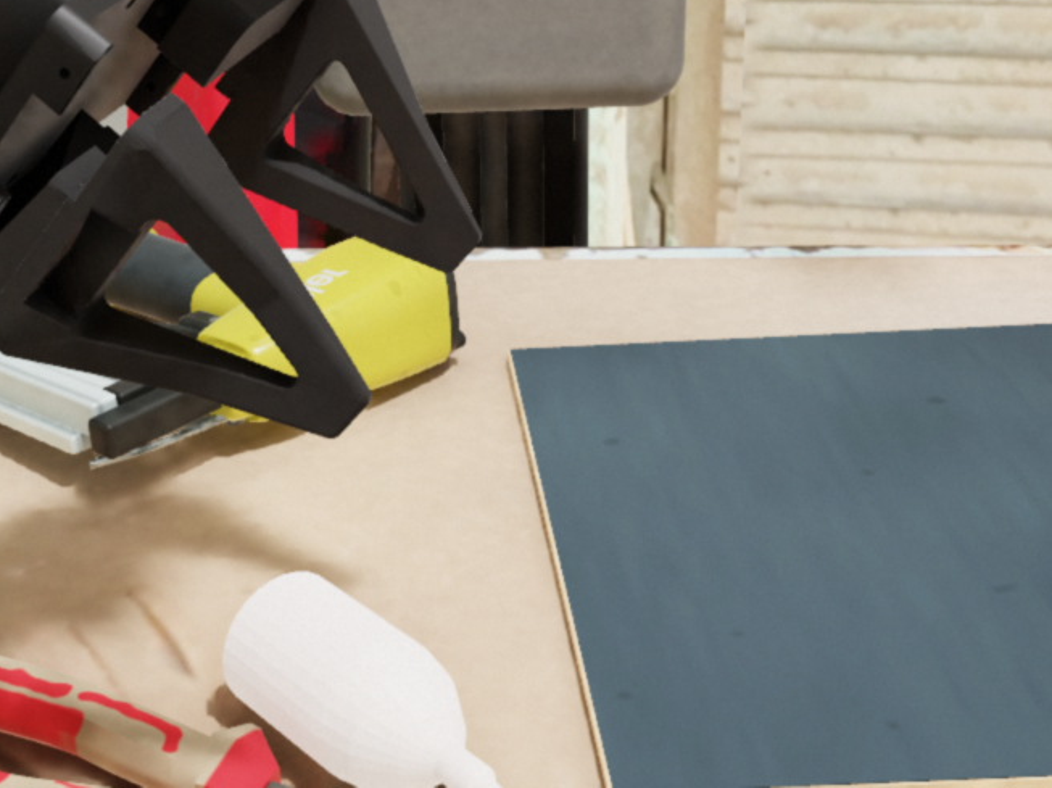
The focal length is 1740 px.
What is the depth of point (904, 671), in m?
0.472
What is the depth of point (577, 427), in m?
0.608
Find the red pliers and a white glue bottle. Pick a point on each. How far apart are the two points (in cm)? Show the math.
Red pliers: at (52, 717), depth ≈ 46.1 cm
White glue bottle: at (340, 703), depth ≈ 43.1 cm
Difference across the image ≈ 7.7 cm
Depth difference = 46.1 - 43.1 = 3.0 cm
Total distance = sqrt(difference across the image^2 + depth difference^2) = sqrt(7.7^2 + 3.0^2) = 8.3 cm
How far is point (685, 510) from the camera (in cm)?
55.5
